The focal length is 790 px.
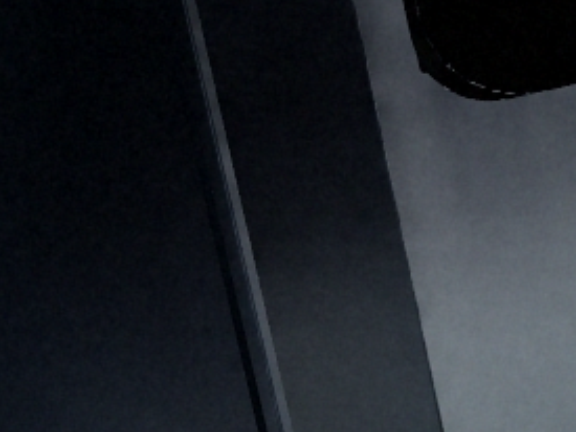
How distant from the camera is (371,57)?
38.54 inches

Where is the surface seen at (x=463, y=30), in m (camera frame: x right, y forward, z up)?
(0.132, 0.588, 0.139)

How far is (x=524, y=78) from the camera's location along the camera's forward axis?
0.59 metres

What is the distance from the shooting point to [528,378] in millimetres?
1000

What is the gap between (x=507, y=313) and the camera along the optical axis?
994 mm

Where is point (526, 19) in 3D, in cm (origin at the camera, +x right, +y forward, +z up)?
(17.7, 58.2, 14.5)

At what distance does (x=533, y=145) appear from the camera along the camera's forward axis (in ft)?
3.17

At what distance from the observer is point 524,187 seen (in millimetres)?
974

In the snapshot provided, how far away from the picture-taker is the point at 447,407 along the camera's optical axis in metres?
1.02

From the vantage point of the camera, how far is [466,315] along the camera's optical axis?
39.39 inches

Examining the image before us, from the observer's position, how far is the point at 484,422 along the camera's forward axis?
3.323ft

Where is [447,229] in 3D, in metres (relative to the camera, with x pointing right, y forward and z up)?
(0.201, 0.991, -0.017)

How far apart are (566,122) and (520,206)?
0.379 feet
